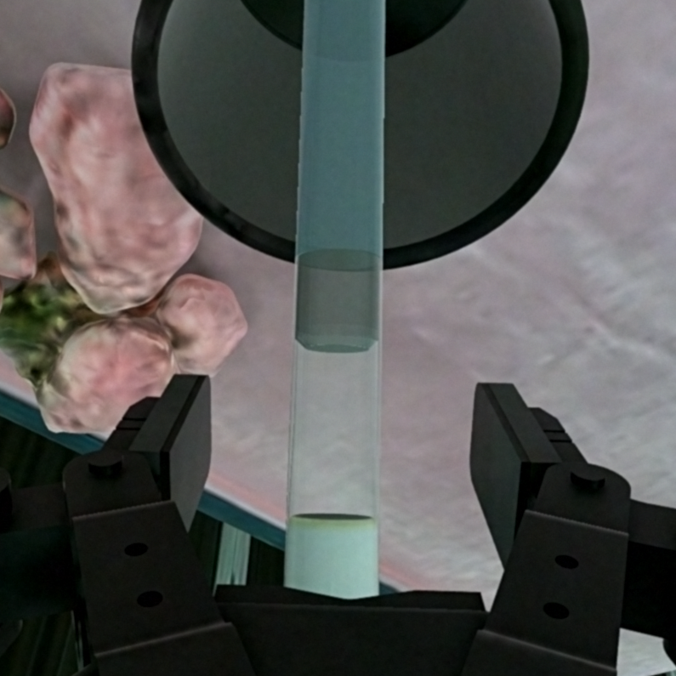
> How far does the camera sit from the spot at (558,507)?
~0.11 metres
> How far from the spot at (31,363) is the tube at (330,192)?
~0.19 metres
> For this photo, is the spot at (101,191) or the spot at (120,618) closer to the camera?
The spot at (120,618)
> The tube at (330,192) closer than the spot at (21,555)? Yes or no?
No
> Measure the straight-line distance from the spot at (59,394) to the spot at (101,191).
~0.11 metres
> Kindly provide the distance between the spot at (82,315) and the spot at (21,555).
~0.19 metres
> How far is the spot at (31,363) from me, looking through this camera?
~0.30 metres
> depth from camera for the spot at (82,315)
~0.29 metres
